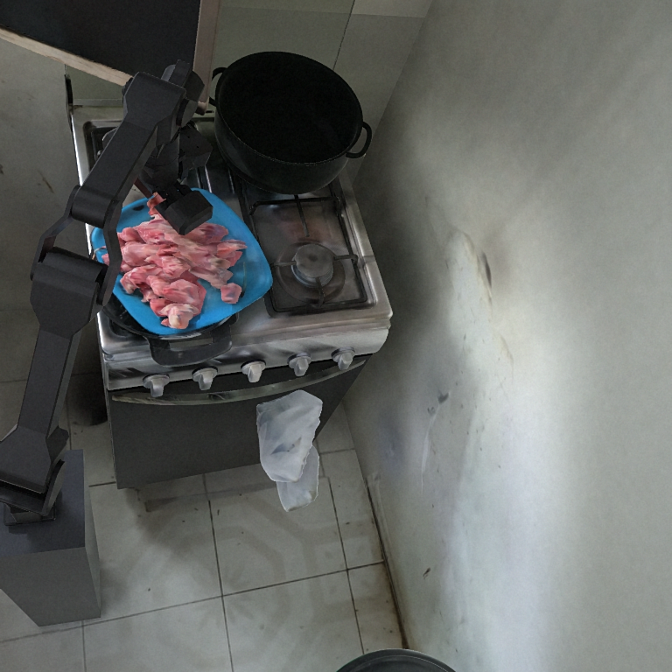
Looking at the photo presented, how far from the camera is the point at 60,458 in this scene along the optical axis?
35.49 inches

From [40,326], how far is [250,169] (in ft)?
1.737

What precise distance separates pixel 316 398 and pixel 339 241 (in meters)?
0.296

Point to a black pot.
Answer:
[262, 102]

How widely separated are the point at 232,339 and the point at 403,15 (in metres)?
0.761

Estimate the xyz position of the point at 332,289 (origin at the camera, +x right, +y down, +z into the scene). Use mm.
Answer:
(-5, -83, 1250)

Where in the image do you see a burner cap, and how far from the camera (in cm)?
[317, 256], 123.6 cm

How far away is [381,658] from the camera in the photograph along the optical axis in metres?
1.396

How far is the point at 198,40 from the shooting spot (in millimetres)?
1035

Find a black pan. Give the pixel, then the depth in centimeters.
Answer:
(166,359), 108.0 centimeters

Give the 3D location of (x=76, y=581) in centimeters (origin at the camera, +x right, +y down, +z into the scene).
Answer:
(-44.2, 41.8, 120.5)

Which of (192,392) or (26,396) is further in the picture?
(192,392)

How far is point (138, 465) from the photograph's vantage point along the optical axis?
161.3cm

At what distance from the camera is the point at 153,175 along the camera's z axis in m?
0.967

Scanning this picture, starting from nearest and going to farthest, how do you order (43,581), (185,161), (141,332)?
1. (185,161)
2. (141,332)
3. (43,581)

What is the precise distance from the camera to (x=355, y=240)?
1309 mm

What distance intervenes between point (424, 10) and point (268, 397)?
839 mm

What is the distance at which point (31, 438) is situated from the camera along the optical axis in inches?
33.69

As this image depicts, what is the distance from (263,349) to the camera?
119.2 cm

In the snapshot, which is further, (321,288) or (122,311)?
(321,288)
